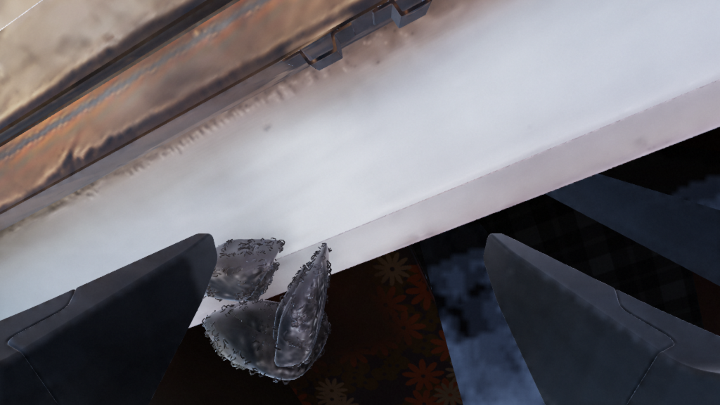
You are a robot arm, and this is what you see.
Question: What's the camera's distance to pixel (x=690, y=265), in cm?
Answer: ~50.1 cm

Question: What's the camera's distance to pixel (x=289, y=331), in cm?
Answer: ~15.2 cm

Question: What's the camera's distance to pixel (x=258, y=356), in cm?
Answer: ~16.2 cm

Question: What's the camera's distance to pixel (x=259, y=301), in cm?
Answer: ~18.9 cm

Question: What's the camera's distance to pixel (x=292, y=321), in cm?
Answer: ~15.0 cm

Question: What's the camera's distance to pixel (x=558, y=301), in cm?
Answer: ~6.5 cm

